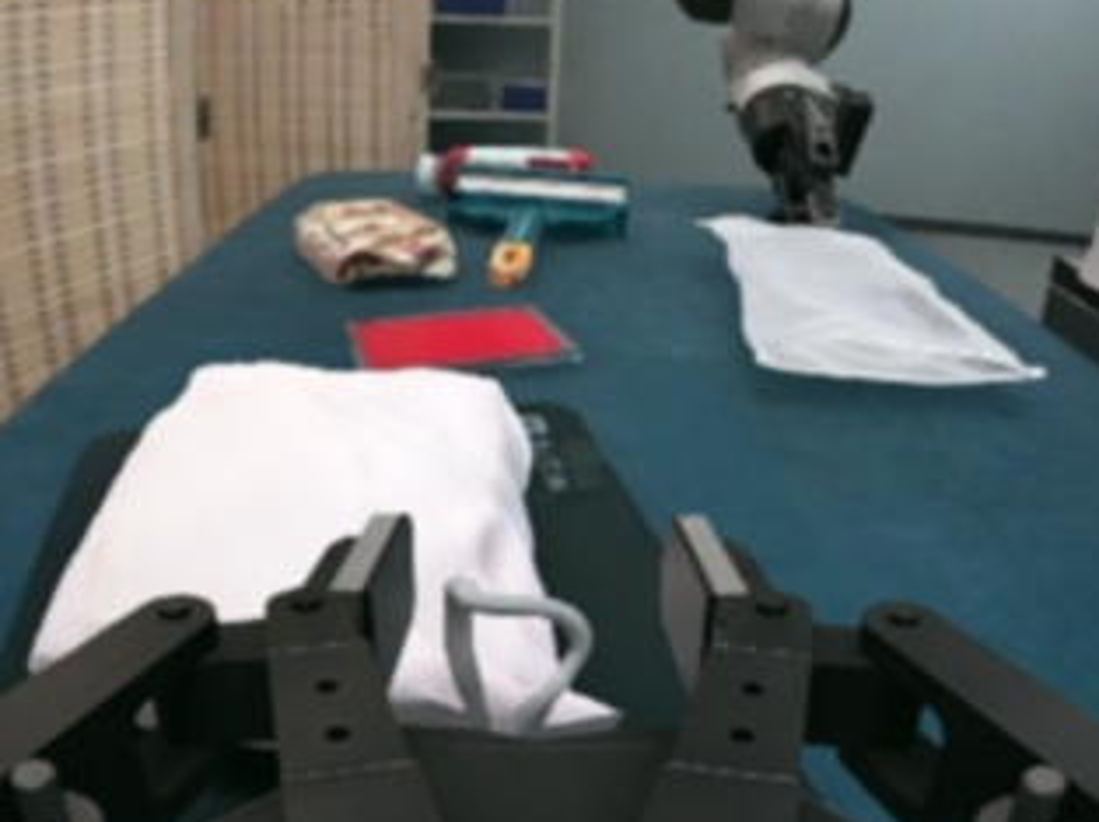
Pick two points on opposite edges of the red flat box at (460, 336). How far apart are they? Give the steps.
Actual span ~ 11.2 cm
Edges: (360, 348), (541, 328)
Apparent span = sqrt((541 - 360)**2 + (348 - 328)**2) = 182 px
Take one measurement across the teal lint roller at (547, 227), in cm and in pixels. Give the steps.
Actual span ~ 16.6 cm
Edges: (448, 221), (626, 233)
Apparent span = sqrt((626 - 448)**2 + (233 - 221)**2) = 178 px
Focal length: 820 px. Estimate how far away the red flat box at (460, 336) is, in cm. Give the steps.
Distance from the camera = focal length * actual span / apparent span = 820 * 11.2 / 182 = 50.5 cm
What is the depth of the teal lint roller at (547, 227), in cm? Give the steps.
Distance from the camera = focal length * actual span / apparent span = 820 * 16.6 / 178 = 76.5 cm
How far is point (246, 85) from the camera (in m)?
1.009
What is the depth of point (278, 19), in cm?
97.8
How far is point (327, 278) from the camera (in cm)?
60.3
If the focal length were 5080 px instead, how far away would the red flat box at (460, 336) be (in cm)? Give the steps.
Distance from the camera = focal length * actual span / apparent span = 5080 * 11.2 / 182 = 312.6 cm
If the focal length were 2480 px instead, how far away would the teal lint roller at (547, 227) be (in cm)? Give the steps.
Distance from the camera = focal length * actual span / apparent span = 2480 * 16.6 / 178 = 231.3 cm
